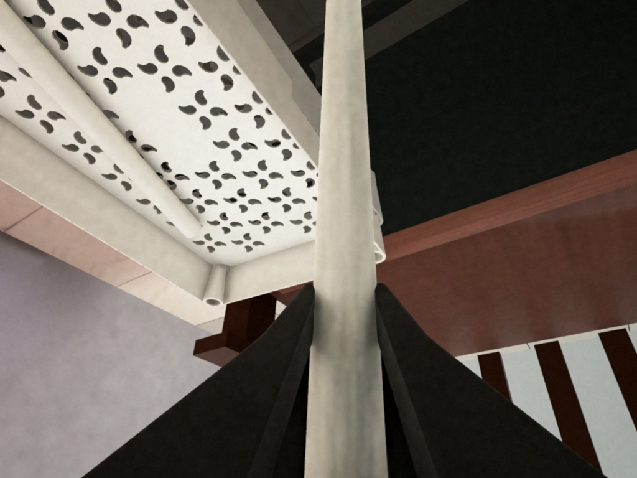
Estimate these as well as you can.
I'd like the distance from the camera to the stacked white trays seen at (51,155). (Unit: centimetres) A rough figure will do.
30
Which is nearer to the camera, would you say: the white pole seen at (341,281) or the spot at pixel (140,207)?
white pole seen at (341,281)
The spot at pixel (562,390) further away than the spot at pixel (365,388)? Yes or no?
Yes
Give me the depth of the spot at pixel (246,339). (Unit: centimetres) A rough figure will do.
69
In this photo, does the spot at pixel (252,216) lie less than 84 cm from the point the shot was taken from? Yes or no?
Yes
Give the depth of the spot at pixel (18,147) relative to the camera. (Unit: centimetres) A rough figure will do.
28
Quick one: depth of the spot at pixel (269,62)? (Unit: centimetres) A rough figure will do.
24
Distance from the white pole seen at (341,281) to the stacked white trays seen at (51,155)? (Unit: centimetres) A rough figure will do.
29
